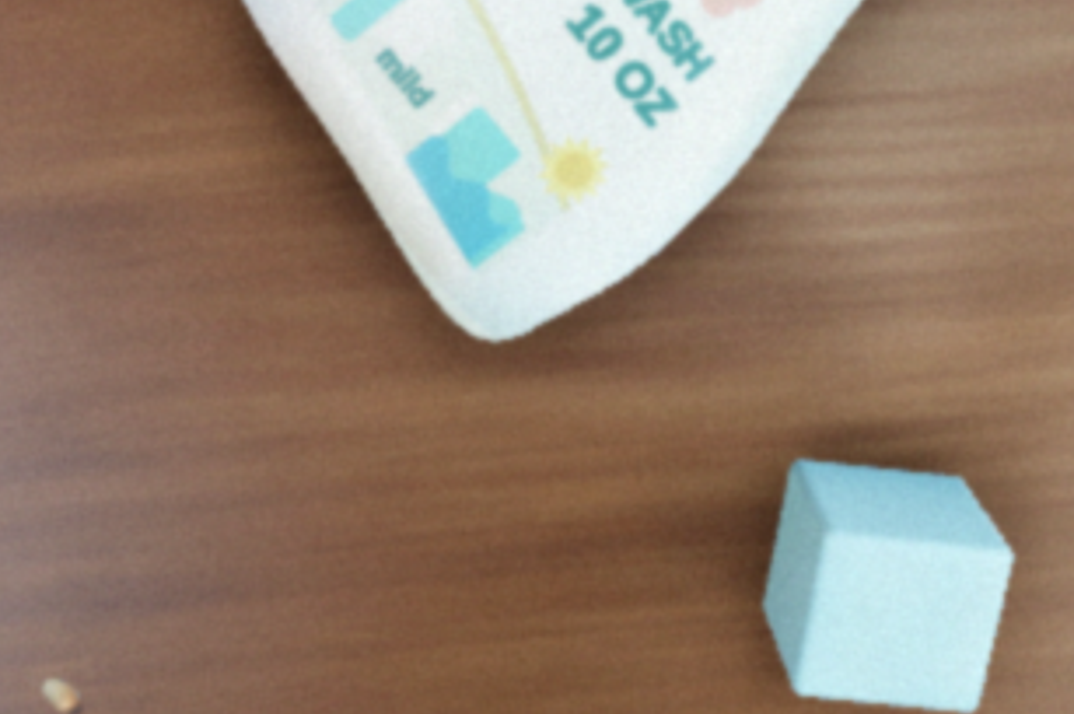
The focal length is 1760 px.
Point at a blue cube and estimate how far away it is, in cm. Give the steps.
Location: (872, 565)
Edge pixels: (769, 573), (1003, 599)
Size in the image = √((1003 - 769)² + (599 - 573)²) = 235 px
Actual size ≈ 3.1 cm
Distance = focal length × actual size / size in the image = 1760 × 3.1 / 235 = 23.2 cm
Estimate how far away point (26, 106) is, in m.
0.222
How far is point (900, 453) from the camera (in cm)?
23.8
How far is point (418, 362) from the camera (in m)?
0.233
